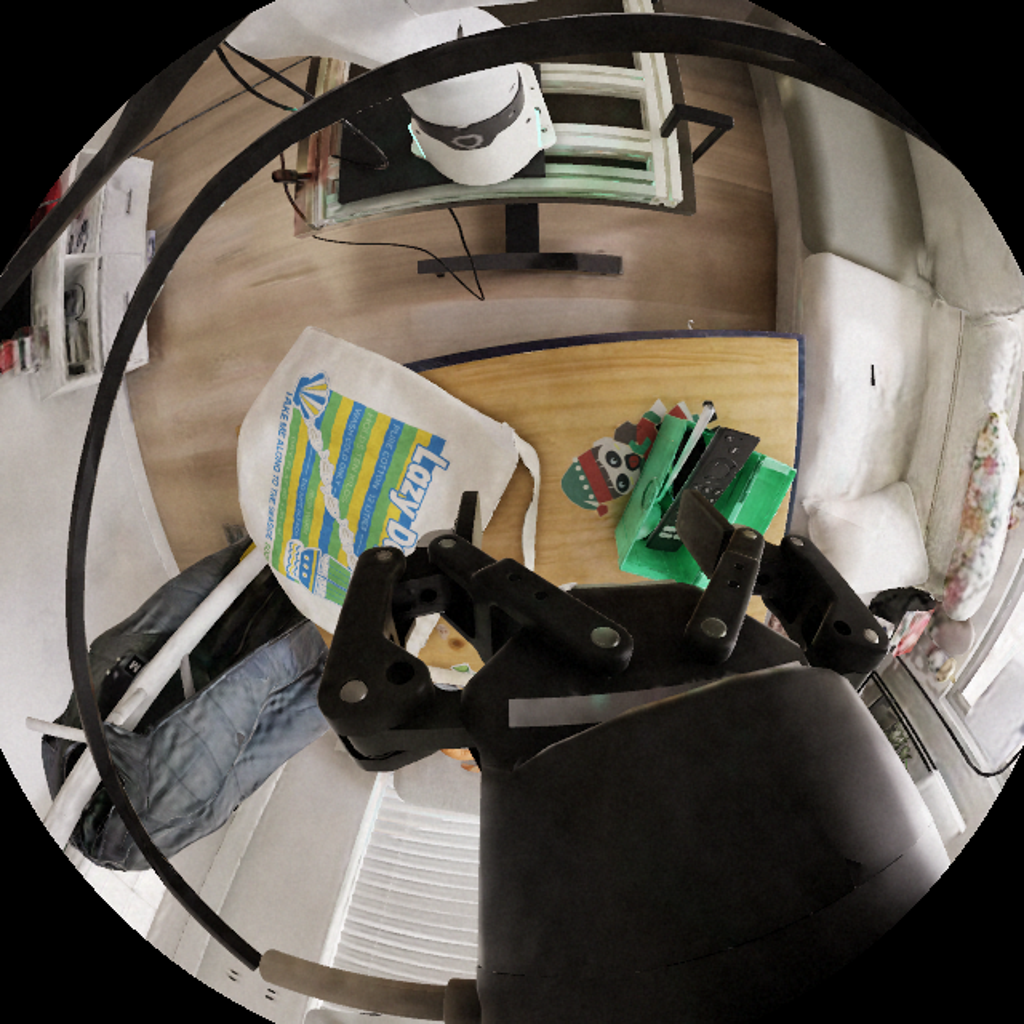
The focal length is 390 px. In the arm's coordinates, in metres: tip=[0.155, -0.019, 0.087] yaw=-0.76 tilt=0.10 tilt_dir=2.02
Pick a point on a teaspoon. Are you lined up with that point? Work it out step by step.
Teaspoon: at (701, 424)
Going straight down, the gripper lands at: (561, 416)
Error right in the image ≈ 0.101 m
Error up in the image ≈ 0.014 m, ignoring height (the point only appears below the landing spot because of the viewpoint)
Image right, in the arm's axes = (cos(yaw), sin(yaw)) = (cos(-0.76), sin(-0.76)) = (0.725, -0.689)
Image up, in the arm's axes = (-sin(yaw), cos(yaw)) = (0.689, 0.725)
Move = error right * image right + error up * image up = 0.101 * (0.725, -0.689) + 0.014 * (0.689, 0.725) = (0.083, -0.059) m
New position = tip + move = (0.155, -0.019) + (0.083, -0.059) = (0.238, -0.078) m
Distance to move = sqrt(0.083^2 + (-0.059)^2) = 0.102 m
Lined up (within 0.02 m)? 0.102 >= 0.02, so no
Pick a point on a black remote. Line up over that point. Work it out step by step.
Black remote: at (716, 476)
Going straight down, the gripper lands at: (561, 416)
Error right in the image ≈ 0.123 m
Error up in the image ≈ -0.028 m
Image right, in the arm's axes = (cos(yaw), sin(yaw)) = (cos(-0.76), sin(-0.76)) = (0.725, -0.689)
Image up, in the arm's axes = (-sin(yaw), cos(yaw)) = (0.689, 0.725)
Move = error right * image right + error up * image up = 0.123 * (0.725, -0.689) + (-0.028) * (0.689, 0.725) = (0.070, -0.105) m
New position = tip + move = (0.155, -0.019) + (0.070, -0.105) = (0.225, -0.124) m
Distance to move = sqrt(0.070^2 + (-0.105)^2) = 0.126 m
Already lined up (within 0.02 m)? 0.126 >= 0.02, so no
